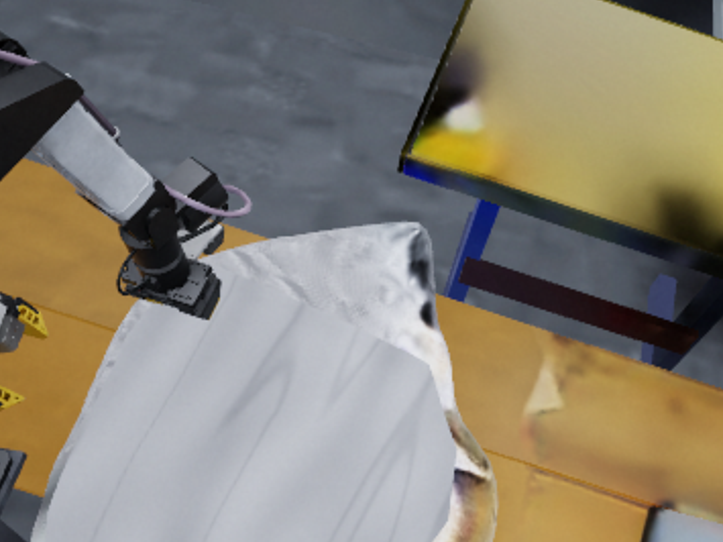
<question>Please tell me the depth of the spot at pixel (82,435) as seen from the camera. (Unit: cm)</question>
<answer>Around 96.3 centimetres</answer>
<question>Tell me the distance between the camera and the spot at pixel (277,380). (Unit: cm)</question>
<answer>Around 102.9 centimetres</answer>
<question>Looking at this photo, what's the depth of the spot at pixel (412,522) in cm?</question>
<answer>Around 99.9 centimetres</answer>
<question>Between the spot at pixel (369,365) and the spot at pixel (233,481), what's the distance in cm?</question>
<answer>Around 23.7 centimetres</answer>
<question>Report the depth value at the spot at pixel (233,481). (Unit: cm)</question>
<answer>Around 95.1 centimetres</answer>
<question>What's the 3D distance the spot at pixel (412,522) to the spot at pixel (438,432) in cm?</question>
<answer>Around 13.3 centimetres</answer>
<question>What is the depth value of the spot at pixel (369,365) in cm?</question>
<answer>Around 104.6 centimetres</answer>
